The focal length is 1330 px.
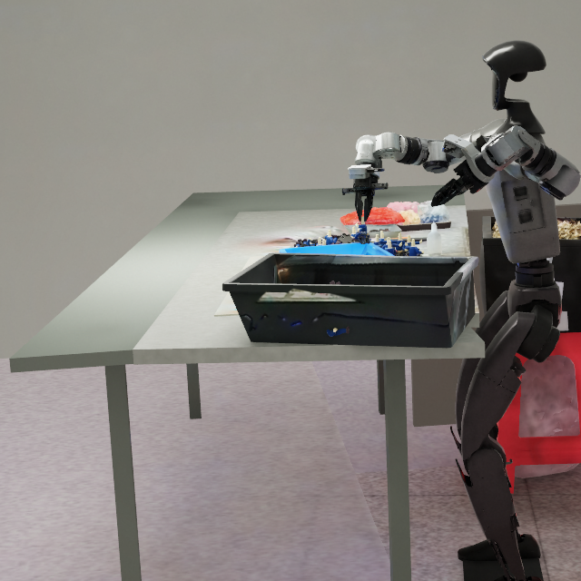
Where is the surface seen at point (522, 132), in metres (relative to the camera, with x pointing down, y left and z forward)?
(-0.308, -0.454, 2.609)

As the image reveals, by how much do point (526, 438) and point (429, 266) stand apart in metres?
1.172

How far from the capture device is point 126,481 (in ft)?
9.122

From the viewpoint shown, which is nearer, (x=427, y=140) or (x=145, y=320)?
(x=145, y=320)

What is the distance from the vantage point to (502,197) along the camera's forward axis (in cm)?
294.3

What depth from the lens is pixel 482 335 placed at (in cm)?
318.4

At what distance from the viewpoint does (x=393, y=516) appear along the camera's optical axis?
9.338ft

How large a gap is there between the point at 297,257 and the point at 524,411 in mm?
1246

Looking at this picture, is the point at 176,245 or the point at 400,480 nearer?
the point at 400,480

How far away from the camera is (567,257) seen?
3613 millimetres

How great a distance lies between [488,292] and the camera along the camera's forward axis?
3653 millimetres

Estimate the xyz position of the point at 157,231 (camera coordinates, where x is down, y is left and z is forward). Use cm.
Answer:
(-17.6, 39.3, 394.0)

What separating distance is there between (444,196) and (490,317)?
63.4 centimetres

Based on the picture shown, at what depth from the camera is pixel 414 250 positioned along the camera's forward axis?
322.0 centimetres

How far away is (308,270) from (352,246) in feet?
1.449

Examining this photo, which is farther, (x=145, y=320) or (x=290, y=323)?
(x=145, y=320)

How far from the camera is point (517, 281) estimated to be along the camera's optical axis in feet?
10.027
